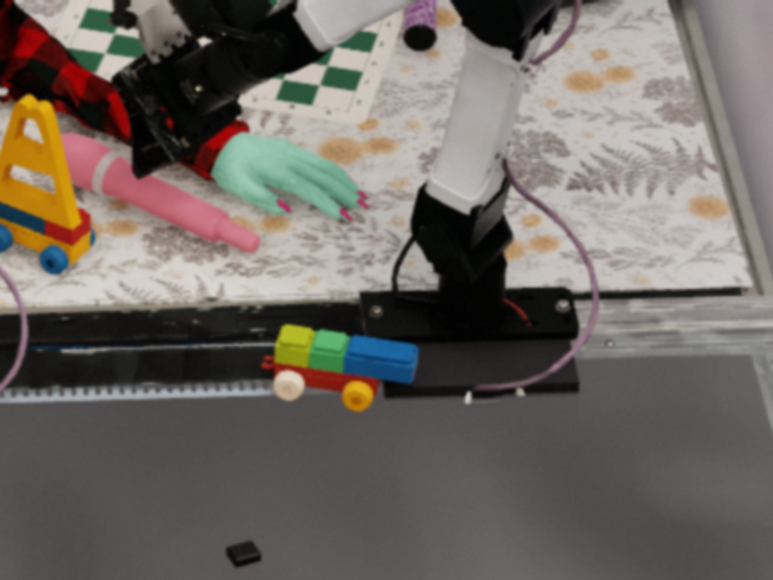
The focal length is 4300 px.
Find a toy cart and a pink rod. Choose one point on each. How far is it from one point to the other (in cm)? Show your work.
Toy cart: at (348, 376), depth: about 392.9 cm
Pink rod: at (91, 171), depth: about 417.5 cm
Difference across the image: about 31.9 cm
Depth difference = 417.5 - 392.9 = 24.6 cm
Straight-line distance = sqrt(difference across the image^2 + depth difference^2) = sqrt(31.9^2 + 24.6^2) = 40.3 cm
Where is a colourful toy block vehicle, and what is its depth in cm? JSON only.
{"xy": [29, 211], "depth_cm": 408.5}
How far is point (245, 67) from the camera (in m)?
3.97
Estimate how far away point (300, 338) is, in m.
3.93
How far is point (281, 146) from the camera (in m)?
4.22
